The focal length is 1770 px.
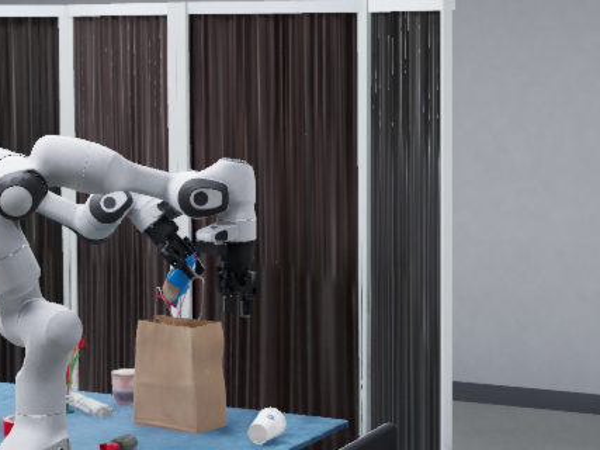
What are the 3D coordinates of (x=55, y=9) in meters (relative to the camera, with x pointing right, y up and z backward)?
(-0.709, 0.625, -5.139)

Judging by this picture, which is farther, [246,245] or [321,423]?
[321,423]

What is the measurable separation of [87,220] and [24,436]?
649 millimetres

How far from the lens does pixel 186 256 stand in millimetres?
4388

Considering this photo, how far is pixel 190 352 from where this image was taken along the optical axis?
14.228 ft

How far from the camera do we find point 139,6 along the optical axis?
4.920 metres

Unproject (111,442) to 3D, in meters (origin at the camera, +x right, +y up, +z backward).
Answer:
(-0.441, -0.508, -4.149)

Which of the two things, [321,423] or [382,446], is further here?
[321,423]

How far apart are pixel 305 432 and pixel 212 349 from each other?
0.307 m

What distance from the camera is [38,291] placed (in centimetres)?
393.1

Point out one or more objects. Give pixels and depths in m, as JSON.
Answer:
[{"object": "blue snack bag", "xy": [174, 283], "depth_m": 4.339}, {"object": "white cup", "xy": [274, 426], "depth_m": 4.257}, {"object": "brown paper bag", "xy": [187, 359], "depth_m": 4.350}]

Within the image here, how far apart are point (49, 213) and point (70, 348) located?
602 millimetres

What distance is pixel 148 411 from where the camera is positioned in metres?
4.445

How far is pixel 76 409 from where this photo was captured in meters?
4.650

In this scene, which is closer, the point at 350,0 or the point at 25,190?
the point at 25,190

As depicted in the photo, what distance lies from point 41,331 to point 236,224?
480 mm

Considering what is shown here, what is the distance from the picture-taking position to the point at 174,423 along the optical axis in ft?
14.424

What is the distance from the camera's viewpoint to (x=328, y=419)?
4.504 meters
